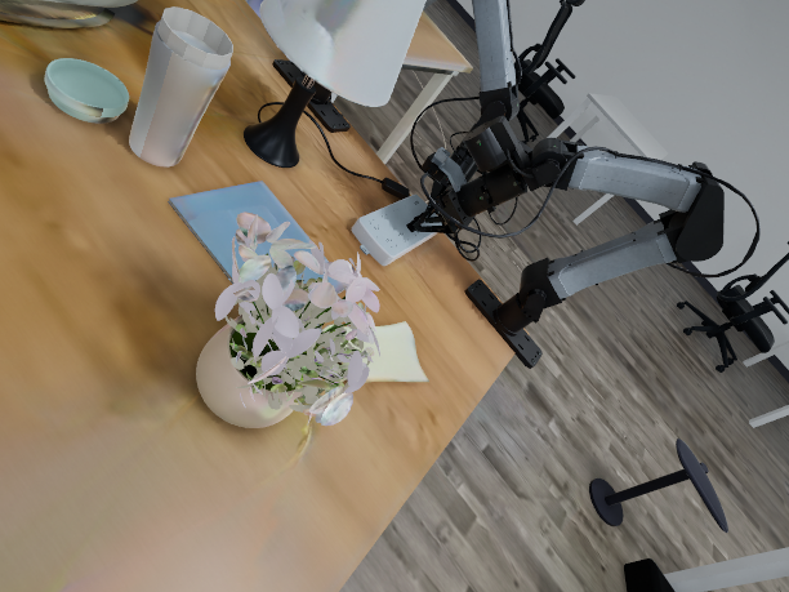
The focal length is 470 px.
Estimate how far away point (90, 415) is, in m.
0.439
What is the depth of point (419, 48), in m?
1.772
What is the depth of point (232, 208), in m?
0.685
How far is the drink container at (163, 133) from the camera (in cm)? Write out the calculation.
Physical size ≈ 19.8 cm
Edges: (162, 166), (200, 15)
Apparent size = √((200 − 162)² + (166 − 15)²) = 156 px
Depth = focal length × physical size / apparent size = 470 × 19.8 / 156 = 59.7 cm
